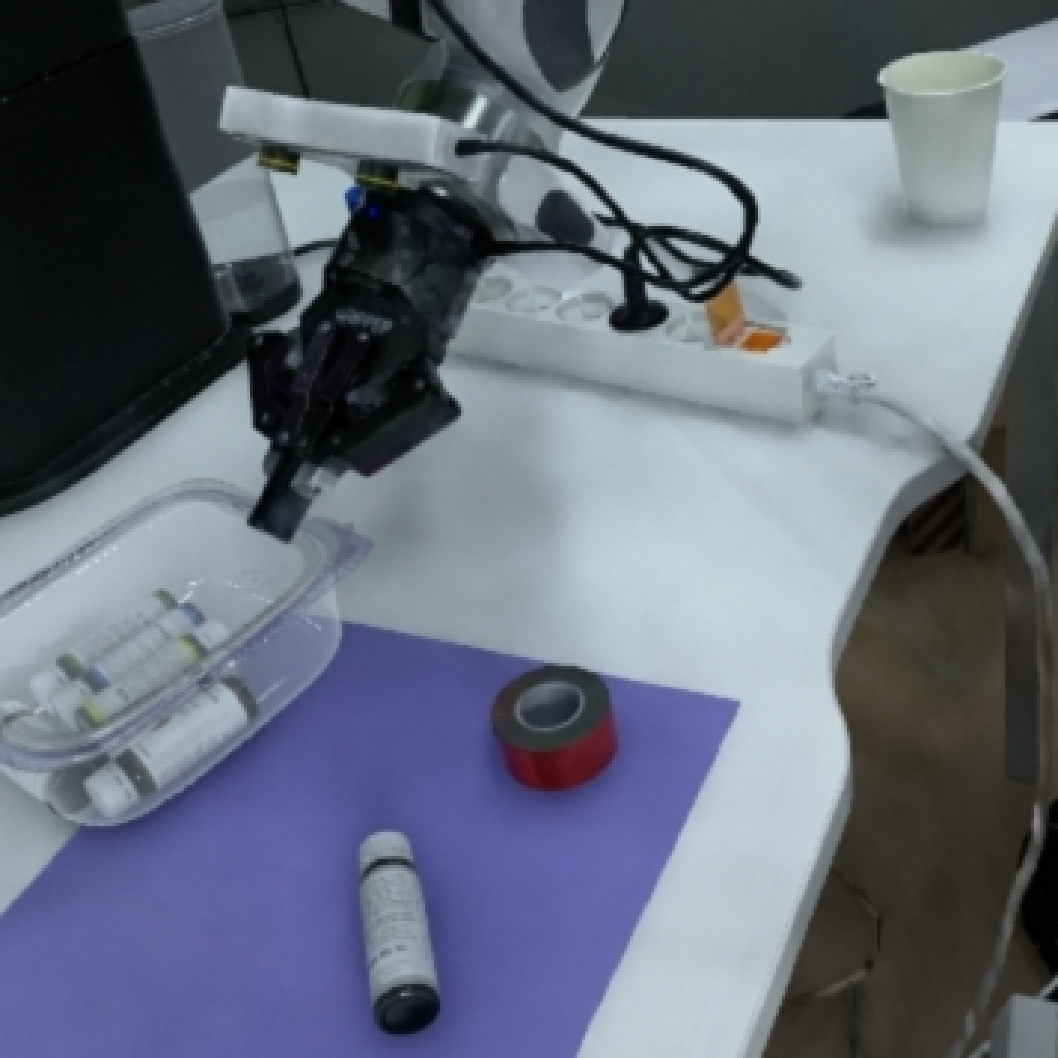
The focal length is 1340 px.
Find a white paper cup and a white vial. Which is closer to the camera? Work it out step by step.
White paper cup: pixel (934, 102), depth ≈ 91.8 cm
White vial: pixel (387, 875), depth ≈ 51.6 cm
Compare the depths: 51.6 < 91.8
Closer to the camera: white vial
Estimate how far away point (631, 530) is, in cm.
72.4
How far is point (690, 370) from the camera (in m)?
0.813
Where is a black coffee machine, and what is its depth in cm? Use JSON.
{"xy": [78, 277], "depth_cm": 85.8}
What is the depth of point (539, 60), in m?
0.616
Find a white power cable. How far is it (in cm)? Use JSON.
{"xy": [1044, 575], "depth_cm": 73.2}
